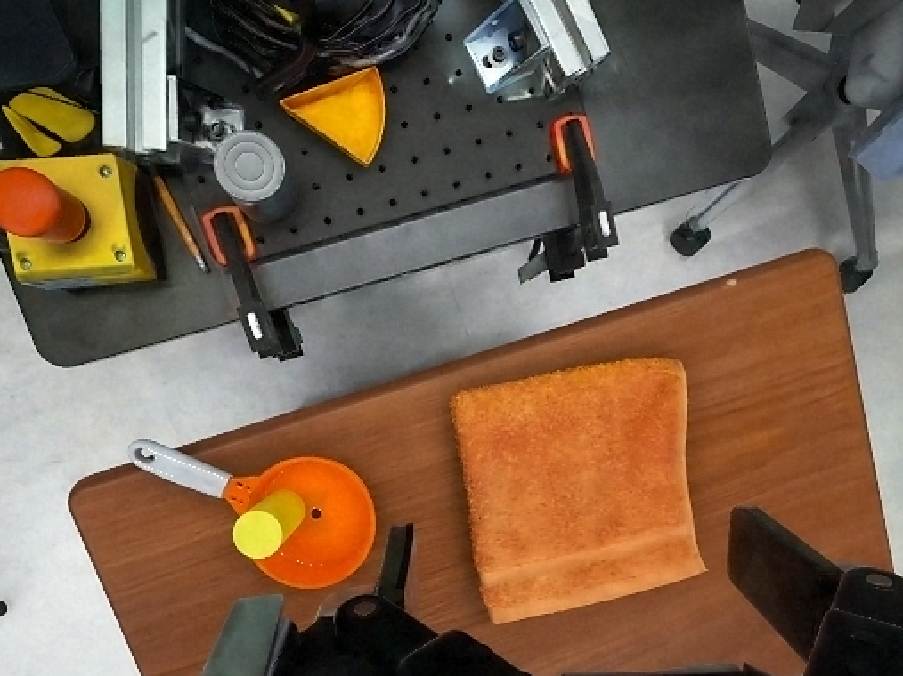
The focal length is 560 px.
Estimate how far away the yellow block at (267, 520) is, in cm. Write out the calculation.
Physical size: about 2.7 cm
Endpoints: (254, 507), (285, 539)
Size in the image = sqrt((285 - 254)^2 + (539 - 507)^2) = 45 px
Distance from the camera = focal length * physical size / size in the image = 560 * 2.7 / 45 = 33.6 cm
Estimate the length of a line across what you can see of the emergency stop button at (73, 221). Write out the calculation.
Physical size: about 8.2 cm
Endpoints: (70, 156), (78, 288)
Size in the image = sqrt((78 - 70)^2 + (288 - 156)^2) = 132 px
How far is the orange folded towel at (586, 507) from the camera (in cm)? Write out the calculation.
Physical size: about 16.8 cm
Endpoints: (562, 371), (603, 601)
Size in the image = sqrt((603 - 562)^2 + (601 - 371)^2) = 234 px
Distance from the camera = focal length * physical size / size in the image = 560 * 16.8 / 234 = 40.2 cm
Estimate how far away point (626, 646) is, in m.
0.454
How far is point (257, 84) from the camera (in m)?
0.374
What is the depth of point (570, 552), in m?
0.409
